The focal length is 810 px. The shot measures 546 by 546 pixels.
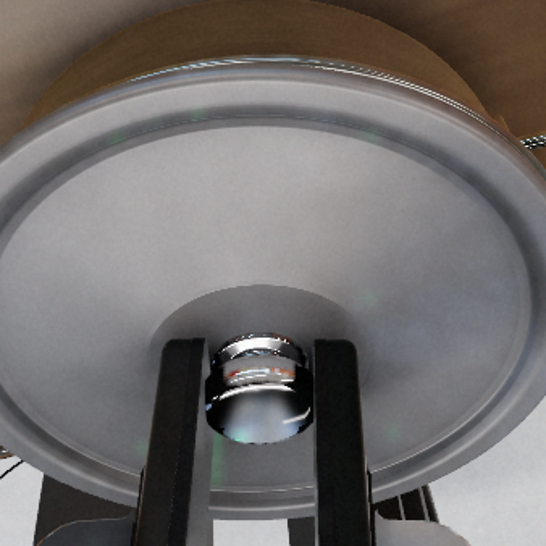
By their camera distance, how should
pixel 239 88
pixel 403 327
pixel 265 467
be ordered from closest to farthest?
1. pixel 239 88
2. pixel 403 327
3. pixel 265 467

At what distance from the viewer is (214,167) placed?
10.2cm

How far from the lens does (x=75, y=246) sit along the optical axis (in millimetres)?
110

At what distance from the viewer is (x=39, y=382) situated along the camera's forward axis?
0.130 meters

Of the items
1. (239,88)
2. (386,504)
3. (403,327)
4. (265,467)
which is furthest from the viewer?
(386,504)

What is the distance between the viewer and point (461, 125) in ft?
0.317

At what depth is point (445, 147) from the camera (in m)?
0.099

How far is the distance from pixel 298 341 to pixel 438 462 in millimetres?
44

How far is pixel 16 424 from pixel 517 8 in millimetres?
105

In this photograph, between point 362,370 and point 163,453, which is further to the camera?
point 362,370

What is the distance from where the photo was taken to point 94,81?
112 millimetres

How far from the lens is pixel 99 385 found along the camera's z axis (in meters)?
0.129

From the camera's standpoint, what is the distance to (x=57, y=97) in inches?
4.63

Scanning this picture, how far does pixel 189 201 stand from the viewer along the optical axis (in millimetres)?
105

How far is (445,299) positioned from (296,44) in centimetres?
4.2

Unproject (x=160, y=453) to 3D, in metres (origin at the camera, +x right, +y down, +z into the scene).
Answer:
(-0.014, 0.023, 0.103)

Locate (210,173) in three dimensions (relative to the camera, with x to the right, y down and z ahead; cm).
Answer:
(-0.8, -1.3, 10.3)

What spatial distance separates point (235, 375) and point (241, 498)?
5.2cm

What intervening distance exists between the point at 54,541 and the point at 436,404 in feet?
0.221

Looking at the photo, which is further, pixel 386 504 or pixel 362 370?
pixel 386 504

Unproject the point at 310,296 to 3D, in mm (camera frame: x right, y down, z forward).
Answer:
(5, 3, 114)

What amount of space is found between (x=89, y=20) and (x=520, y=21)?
6.8 centimetres
